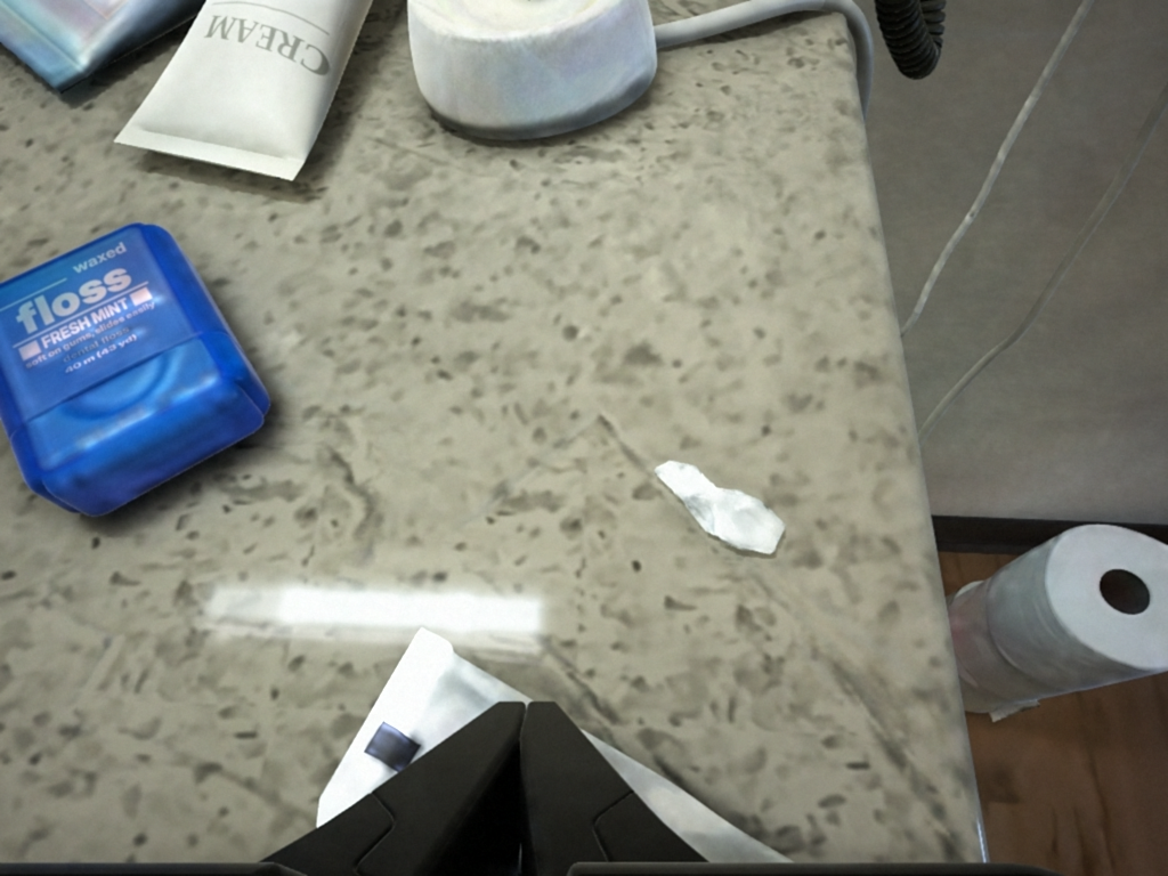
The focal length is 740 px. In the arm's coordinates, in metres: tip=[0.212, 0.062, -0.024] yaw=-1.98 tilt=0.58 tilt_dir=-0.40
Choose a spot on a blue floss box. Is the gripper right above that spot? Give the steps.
Blue floss box: pixel (92, 376)
Spot straight below the gripper: (531, 743)
Offset right in the image ≈ -0.080 m
Offset up in the image ≈ 0.060 m
Image right, in the arm's axes = (cos(yaw), sin(yaw)) = (cos(-1.98), sin(-1.98)) = (-0.398, -0.917)
Image up, in the arm's axes = (-sin(yaw), cos(yaw)) = (0.917, -0.398)
Move = offset right × image right + offset up × image up = -0.080 × (-0.398, -0.917) + 0.060 × (0.917, -0.398) = (0.087, 0.049) m
Target = tip + move = (0.212, 0.062) + (0.087, 0.049) = (0.299, 0.111) m
Distance to move = √(0.087² + 0.049²) = 0.100 m
Lined up (within 0.02 m)? 0.100 ≥ 0.02, so no
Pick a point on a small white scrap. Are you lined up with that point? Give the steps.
Small white scrap: pixel (744, 519)
Spot straight below the gripper: (531, 743)
Offset right in the image ≈ 0.038 m
Offset up in the image ≈ 0.038 m
Image right, in the arm's axes = (cos(yaw), sin(yaw)) = (cos(-1.98), sin(-1.98)) = (-0.398, -0.917)
Image up, in the arm's axes = (-sin(yaw), cos(yaw)) = (0.917, -0.398)
Move = offset right × image right + offset up × image up = 0.038 × (-0.398, -0.917) + 0.038 × (0.917, -0.398) = (0.020, -0.050) m
Target = tip + move = (0.212, 0.062) + (0.020, -0.050) = (0.232, 0.012) m
Distance to move = √(0.020² + (-0.050)²) = 0.054 m
Lined up (within 0.02 m)? 0.054 ≥ 0.02, so no
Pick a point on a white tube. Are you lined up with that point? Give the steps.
White tube: pixel (256, 62)
Spot straight below the gripper: (531, 743)
Offset right in the image ≈ -0.067 m
Offset up in the image ≈ 0.145 m
Image right, in the arm's axes = (cos(yaw), sin(yaw)) = (cos(-1.98), sin(-1.98)) = (-0.398, -0.917)
Image up, in the arm's axes = (-sin(yaw), cos(yaw)) = (0.917, -0.398)
Move = offset right × image right + offset up × image up = -0.067 × (-0.398, -0.917) + 0.145 × (0.917, -0.398) = (0.160, 0.004) m
Target = tip + move = (0.212, 0.062) + (0.160, 0.004) = (0.372, 0.066) m
Distance to move = √(0.160² + 0.004²) = 0.160 m
Lined up (within 0.02 m)? 0.160 ≥ 0.02, so no
